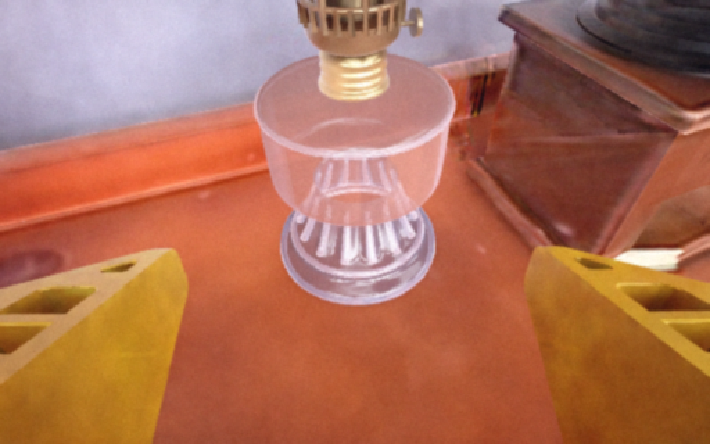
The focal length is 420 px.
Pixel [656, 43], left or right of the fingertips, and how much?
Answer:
9.8 centimeters right or so.
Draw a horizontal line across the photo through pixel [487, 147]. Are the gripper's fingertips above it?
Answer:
No.
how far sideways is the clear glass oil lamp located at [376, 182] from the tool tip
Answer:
0.7 centimeters right to line up with the clear glass oil lamp located at [376, 182].
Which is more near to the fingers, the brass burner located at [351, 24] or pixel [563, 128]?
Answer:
It's the brass burner located at [351, 24] that's closer.
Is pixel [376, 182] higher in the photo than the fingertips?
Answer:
Yes.
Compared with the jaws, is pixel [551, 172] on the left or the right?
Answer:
I'm going with right.
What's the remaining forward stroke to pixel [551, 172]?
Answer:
It's 7.9 centimeters.
